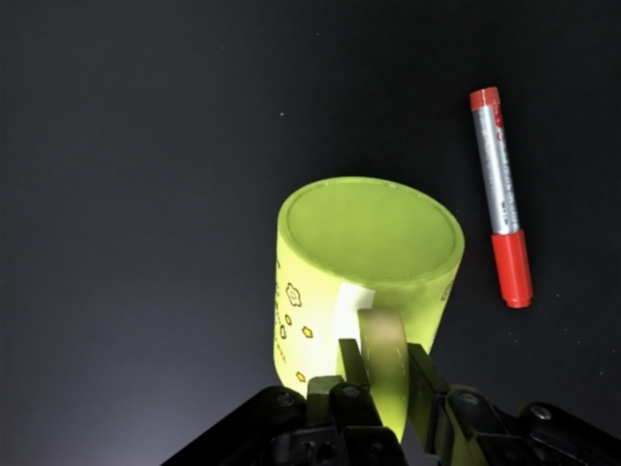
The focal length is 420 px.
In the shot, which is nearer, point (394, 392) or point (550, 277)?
point (394, 392)

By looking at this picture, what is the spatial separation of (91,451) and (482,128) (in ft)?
1.112

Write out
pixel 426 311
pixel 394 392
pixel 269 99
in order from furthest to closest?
pixel 269 99 > pixel 426 311 > pixel 394 392

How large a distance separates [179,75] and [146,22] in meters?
0.037

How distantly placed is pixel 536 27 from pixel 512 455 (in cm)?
27.1

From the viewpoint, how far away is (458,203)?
0.277 meters

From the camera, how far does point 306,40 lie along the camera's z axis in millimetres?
265

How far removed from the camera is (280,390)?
115mm

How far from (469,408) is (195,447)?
7.2cm

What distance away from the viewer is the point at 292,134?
0.270 m

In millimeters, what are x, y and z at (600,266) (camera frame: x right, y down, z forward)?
(197, 23, 283)

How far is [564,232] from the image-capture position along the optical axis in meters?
0.280

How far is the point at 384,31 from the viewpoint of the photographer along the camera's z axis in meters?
0.265

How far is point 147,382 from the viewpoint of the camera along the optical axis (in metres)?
0.285

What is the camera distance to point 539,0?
0.869ft

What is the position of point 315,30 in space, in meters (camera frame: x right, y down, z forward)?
(0.003, -0.128, 0.264)

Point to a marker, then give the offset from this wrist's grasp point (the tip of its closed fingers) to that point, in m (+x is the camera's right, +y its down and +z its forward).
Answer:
(506, 224), offset (0.096, -0.057, 0.098)

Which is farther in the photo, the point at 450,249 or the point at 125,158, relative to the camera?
the point at 125,158
